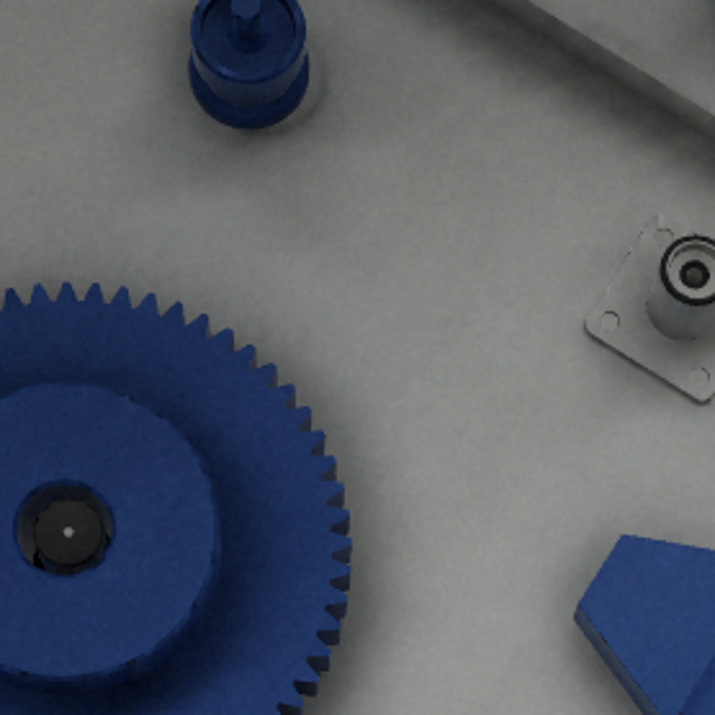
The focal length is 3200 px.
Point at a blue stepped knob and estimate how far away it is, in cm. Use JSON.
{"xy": [232, 52], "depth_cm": 37.1}
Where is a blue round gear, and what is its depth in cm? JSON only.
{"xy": [42, 410], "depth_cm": 35.1}
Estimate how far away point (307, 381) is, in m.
0.38
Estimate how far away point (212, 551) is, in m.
0.35
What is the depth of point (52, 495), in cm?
35.3
